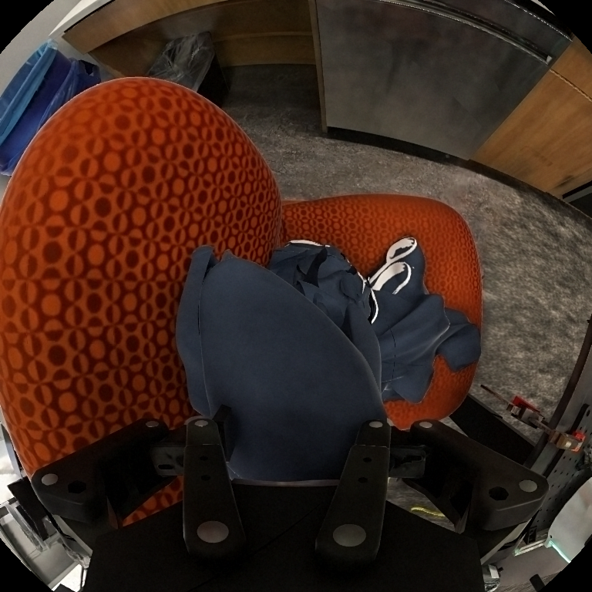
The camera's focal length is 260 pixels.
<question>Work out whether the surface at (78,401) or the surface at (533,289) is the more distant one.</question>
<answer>the surface at (533,289)</answer>
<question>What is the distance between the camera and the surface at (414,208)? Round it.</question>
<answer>approx. 47 cm</answer>
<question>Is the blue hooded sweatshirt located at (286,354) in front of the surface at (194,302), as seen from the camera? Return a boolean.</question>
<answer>true</answer>
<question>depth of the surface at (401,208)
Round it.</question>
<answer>approx. 47 cm</answer>
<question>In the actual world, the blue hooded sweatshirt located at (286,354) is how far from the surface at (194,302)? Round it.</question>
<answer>approx. 9 cm</answer>
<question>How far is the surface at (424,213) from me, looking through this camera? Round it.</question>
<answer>approx. 47 cm</answer>
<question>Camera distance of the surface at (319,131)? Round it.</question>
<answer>approx. 101 cm</answer>
